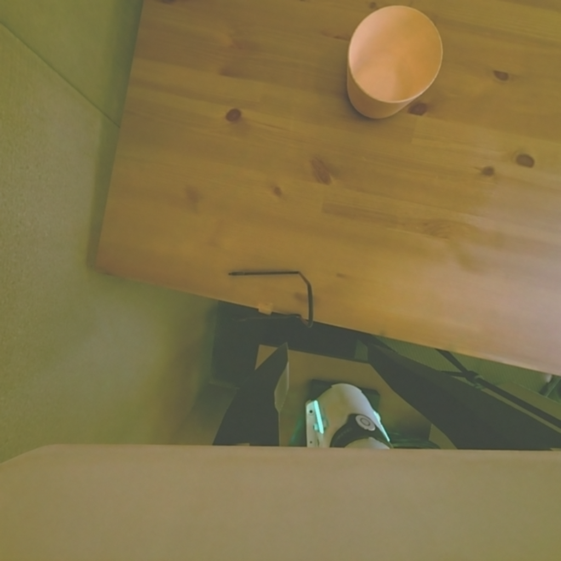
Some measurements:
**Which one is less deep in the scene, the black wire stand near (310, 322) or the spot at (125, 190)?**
The black wire stand near (310, 322).

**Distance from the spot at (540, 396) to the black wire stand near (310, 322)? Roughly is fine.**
About 154 cm.

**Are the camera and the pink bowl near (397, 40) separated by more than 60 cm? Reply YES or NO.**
NO.

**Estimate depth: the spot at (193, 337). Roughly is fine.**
About 78 cm.

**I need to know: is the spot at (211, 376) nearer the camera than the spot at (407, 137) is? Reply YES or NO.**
NO.

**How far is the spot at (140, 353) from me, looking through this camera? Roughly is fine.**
About 48 cm.

